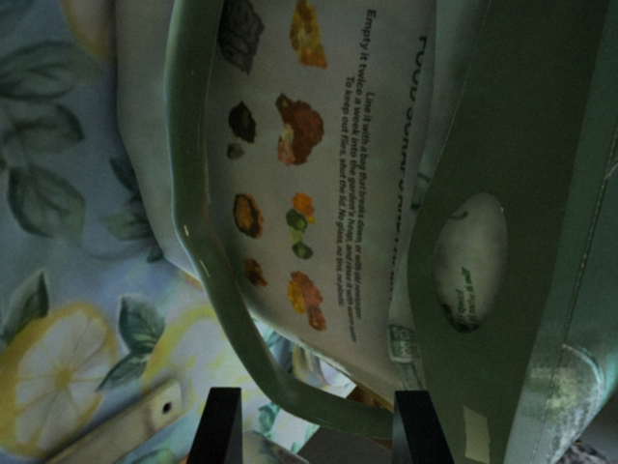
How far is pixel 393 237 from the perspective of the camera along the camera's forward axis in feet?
0.64

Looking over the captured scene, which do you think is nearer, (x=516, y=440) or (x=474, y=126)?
(x=474, y=126)

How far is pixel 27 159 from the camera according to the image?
25.2 cm

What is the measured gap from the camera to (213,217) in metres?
0.26

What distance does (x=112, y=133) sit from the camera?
0.930 feet

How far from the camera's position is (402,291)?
7.13 inches

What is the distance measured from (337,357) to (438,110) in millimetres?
135

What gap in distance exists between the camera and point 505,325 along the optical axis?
16.6cm

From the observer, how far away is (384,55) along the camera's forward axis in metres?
0.18

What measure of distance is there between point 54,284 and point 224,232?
3.56 inches

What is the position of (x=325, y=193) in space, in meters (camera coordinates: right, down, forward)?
(0.006, -0.013, 0.207)

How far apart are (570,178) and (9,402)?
26.3 centimetres

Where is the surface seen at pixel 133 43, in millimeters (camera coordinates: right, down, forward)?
(-76, -82, 259)

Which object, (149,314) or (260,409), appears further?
(260,409)

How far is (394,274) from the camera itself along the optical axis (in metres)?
0.20

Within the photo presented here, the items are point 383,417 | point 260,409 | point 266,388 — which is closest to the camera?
point 266,388

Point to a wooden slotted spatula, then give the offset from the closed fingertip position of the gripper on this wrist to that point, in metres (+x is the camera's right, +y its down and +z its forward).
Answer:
[100, 442], offset (-0.116, 0.071, 0.194)

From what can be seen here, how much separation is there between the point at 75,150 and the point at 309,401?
0.16 metres
